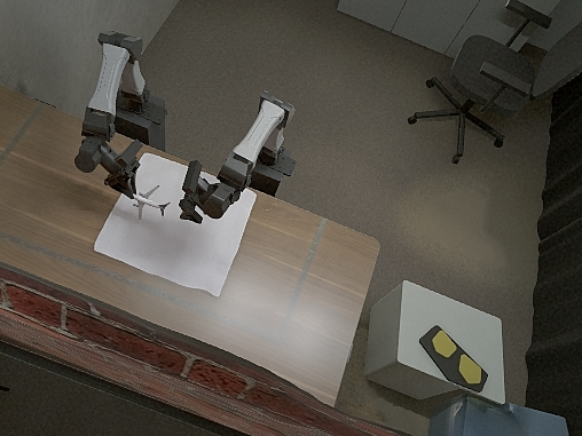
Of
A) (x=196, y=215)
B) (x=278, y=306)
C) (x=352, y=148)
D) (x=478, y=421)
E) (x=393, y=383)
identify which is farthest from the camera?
(x=352, y=148)

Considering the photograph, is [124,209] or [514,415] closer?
[124,209]

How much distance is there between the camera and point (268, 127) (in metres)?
1.360

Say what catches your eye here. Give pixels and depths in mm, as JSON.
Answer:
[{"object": "white box", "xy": [395, 357], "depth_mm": 2104}]

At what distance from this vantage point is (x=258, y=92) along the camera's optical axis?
10.093 feet

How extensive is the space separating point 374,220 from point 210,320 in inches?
60.17

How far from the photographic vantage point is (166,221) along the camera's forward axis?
1.638 meters

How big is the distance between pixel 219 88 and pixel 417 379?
1952mm

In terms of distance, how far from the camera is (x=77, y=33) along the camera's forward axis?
2.225 m

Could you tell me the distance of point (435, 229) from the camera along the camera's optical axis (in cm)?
290.8

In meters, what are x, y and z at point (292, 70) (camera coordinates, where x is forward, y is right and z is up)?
(3.213, 0.011, 0.931)

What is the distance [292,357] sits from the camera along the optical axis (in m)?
1.530

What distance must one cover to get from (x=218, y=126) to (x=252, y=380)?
2328 mm

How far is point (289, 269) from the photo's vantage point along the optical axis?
65.22 inches

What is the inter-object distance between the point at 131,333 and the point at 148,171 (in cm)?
105.1

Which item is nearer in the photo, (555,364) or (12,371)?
(12,371)

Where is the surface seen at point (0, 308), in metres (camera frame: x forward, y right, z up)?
(0.778, -0.450, -0.140)

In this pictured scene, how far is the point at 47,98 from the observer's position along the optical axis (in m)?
2.193
